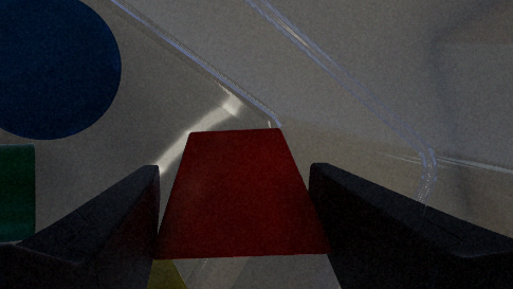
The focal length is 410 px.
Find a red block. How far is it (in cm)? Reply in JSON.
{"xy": [228, 215], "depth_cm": 9.6}
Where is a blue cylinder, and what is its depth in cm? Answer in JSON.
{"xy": [32, 46], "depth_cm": 7.7}
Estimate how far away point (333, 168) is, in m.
0.10
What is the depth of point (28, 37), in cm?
7.6
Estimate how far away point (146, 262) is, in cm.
9.1
